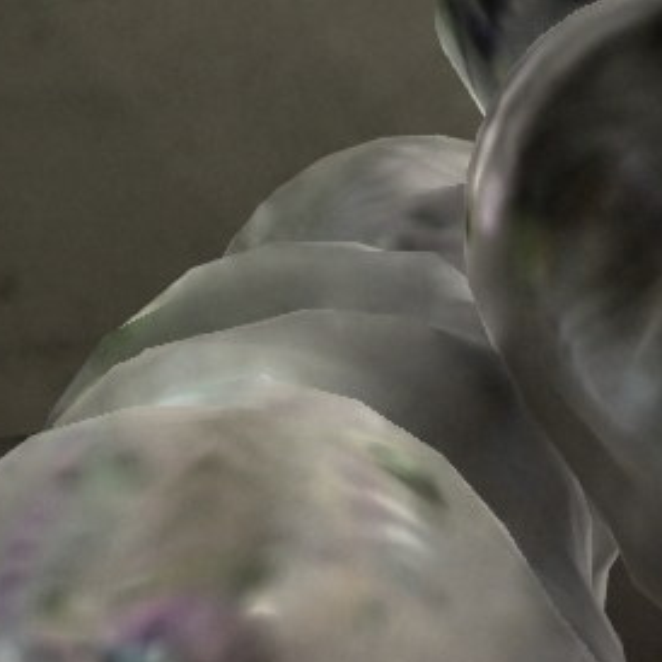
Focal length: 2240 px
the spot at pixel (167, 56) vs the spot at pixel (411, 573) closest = The spot at pixel (411, 573).
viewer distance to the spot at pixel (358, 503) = 18.6 cm.
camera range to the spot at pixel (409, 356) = 22.6 cm.
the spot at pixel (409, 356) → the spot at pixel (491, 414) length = 1.1 cm.
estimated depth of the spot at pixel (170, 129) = 40.8 cm.
